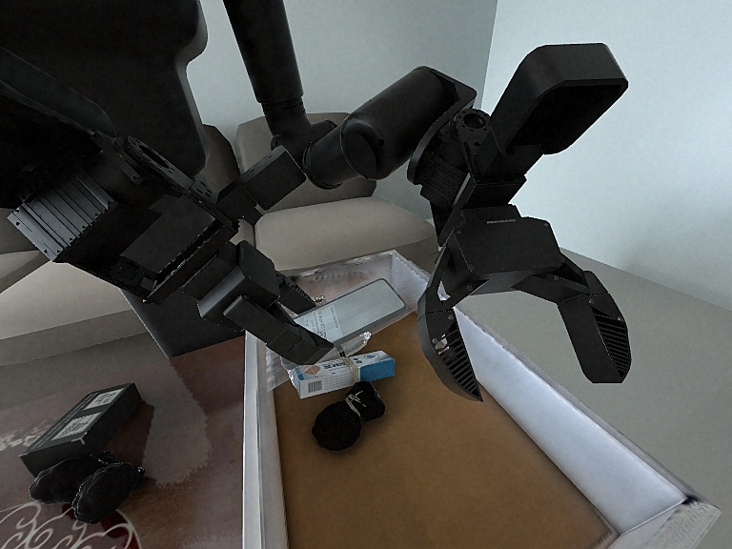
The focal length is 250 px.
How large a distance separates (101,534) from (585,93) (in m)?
0.58

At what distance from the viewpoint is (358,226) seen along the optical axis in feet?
4.11

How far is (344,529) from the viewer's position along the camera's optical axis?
25.7 centimetres

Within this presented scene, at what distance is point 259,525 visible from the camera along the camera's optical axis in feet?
0.61

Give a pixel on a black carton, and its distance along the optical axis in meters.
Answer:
[95,434], 0.312 meters

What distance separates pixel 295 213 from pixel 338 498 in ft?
4.63

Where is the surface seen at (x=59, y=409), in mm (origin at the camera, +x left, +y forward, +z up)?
(486, 394, -214)

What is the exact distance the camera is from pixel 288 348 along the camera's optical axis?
24.0 cm

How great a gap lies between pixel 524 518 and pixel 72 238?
1.517 ft

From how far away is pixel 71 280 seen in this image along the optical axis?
0.92 meters

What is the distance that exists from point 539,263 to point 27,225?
0.36 m

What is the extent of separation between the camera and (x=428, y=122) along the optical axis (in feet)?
0.90

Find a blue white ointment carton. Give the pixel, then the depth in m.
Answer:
[320, 379], 0.339 m

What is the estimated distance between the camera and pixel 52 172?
16.0 centimetres

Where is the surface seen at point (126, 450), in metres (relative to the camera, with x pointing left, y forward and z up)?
(0.326, 0.337, -0.239)

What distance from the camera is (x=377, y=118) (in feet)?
0.81

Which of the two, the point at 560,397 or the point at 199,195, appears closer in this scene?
the point at 199,195

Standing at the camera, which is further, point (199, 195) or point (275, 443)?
point (275, 443)

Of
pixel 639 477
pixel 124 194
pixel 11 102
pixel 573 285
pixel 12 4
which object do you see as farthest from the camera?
pixel 12 4
